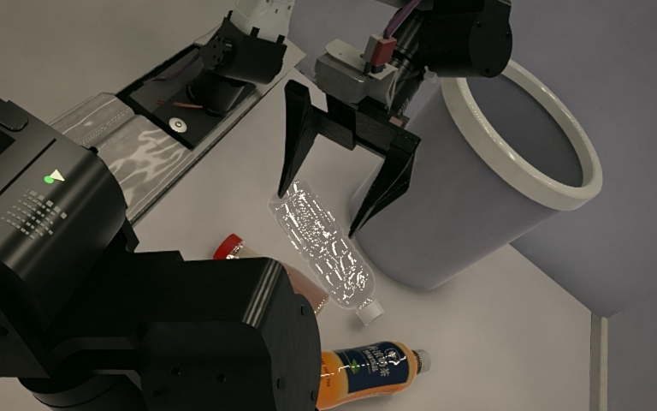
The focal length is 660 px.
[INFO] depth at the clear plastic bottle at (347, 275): 830 millimetres
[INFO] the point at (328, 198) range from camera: 994 millimetres
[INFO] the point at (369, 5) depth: 1086 millimetres
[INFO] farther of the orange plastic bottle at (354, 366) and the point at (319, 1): the point at (319, 1)
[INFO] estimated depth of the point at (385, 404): 818 millimetres
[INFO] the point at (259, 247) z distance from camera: 857 millimetres
